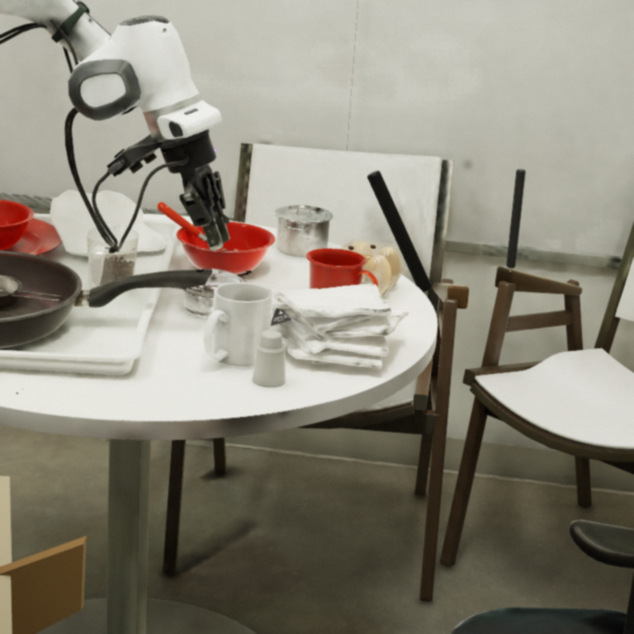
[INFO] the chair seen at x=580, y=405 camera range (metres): 2.87
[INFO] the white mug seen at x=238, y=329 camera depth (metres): 2.04
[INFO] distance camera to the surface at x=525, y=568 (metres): 3.02
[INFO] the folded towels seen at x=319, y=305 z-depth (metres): 2.09
